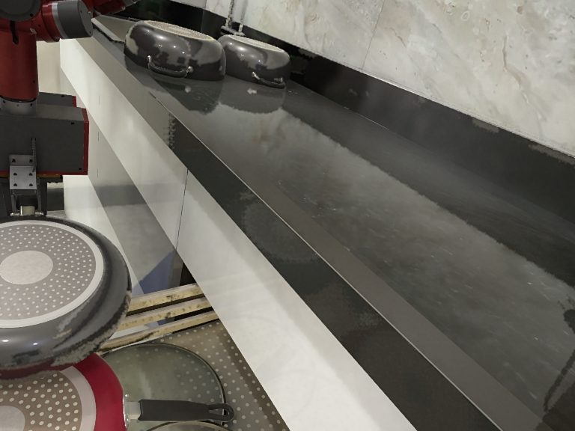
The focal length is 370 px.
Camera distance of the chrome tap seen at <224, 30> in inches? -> Estimated at 54.1 inches.
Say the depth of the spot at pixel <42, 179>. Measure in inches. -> 19.8 inches, roughly.
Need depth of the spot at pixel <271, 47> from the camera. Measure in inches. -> Close to 41.2 inches.
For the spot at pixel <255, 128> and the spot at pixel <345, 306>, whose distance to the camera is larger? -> The spot at pixel <255, 128> is the more distant one.
